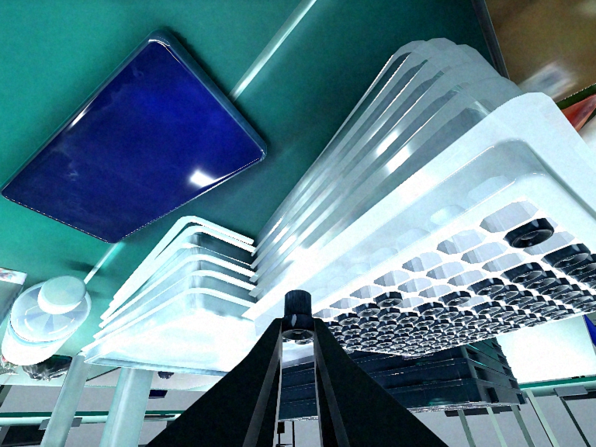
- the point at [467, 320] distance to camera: 185 millimeters
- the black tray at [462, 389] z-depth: 266 millimeters
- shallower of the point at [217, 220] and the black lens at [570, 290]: the black lens at [570, 290]
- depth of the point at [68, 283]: 250 millimeters
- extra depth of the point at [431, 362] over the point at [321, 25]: 172 millimeters
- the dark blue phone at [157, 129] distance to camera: 144 millimeters
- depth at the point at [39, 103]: 141 millimeters
